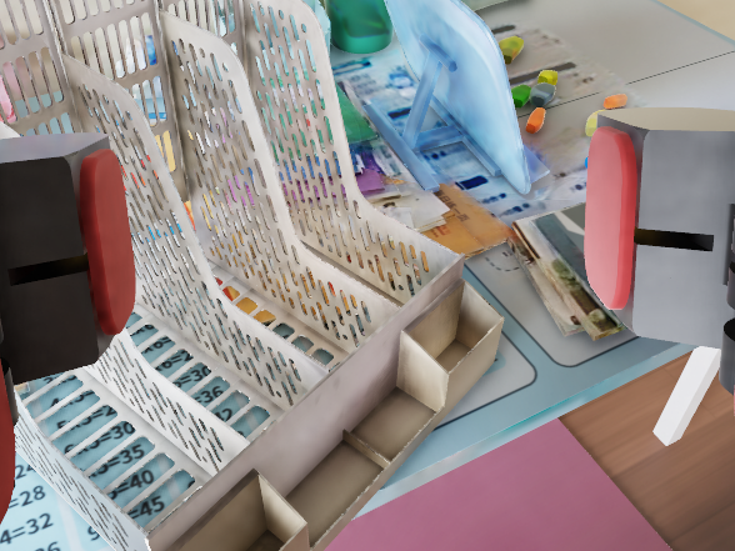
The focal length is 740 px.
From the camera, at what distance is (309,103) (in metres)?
0.63

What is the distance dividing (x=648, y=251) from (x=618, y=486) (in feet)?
4.64

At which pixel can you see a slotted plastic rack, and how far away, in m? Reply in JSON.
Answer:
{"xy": [235, 506], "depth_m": 0.486}

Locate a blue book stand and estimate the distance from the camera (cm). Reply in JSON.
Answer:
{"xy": [431, 13], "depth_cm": 78.1}

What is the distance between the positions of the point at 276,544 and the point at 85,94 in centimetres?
35.0

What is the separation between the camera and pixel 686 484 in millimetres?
1423

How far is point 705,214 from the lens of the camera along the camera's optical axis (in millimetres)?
125

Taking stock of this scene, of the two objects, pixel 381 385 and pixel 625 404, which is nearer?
pixel 381 385

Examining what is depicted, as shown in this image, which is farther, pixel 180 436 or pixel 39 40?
pixel 180 436

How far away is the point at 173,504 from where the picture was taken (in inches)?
21.74

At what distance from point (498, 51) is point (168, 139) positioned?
1.395ft

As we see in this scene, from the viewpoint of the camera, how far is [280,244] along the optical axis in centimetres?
63.1

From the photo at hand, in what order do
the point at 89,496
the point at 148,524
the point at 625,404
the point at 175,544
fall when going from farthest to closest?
1. the point at 625,404
2. the point at 148,524
3. the point at 89,496
4. the point at 175,544

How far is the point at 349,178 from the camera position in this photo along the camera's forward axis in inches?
25.58

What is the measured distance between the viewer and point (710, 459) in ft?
4.80

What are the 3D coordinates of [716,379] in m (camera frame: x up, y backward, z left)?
(-0.224, -1.605, -0.756)

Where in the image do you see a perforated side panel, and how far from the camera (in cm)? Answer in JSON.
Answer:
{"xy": [306, 15], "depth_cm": 57.6}

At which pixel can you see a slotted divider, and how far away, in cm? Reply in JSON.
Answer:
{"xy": [171, 30], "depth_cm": 56.3}

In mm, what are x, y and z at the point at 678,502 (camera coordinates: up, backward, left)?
(-427, -1395, -583)

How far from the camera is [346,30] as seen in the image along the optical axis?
103.5 centimetres
